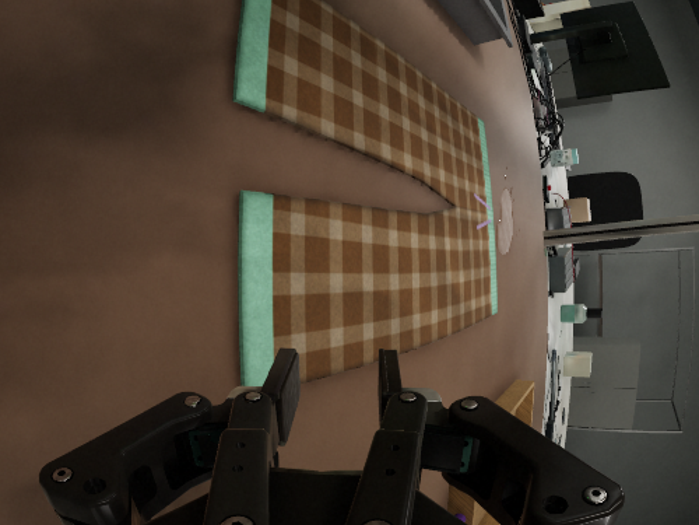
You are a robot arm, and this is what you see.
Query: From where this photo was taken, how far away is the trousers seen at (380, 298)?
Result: approximately 34 centimetres
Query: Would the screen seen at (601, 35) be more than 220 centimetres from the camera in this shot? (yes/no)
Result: no
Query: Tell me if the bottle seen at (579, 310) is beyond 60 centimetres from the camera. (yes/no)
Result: yes
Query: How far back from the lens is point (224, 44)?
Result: approximately 22 centimetres
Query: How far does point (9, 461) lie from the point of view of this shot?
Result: approximately 12 centimetres
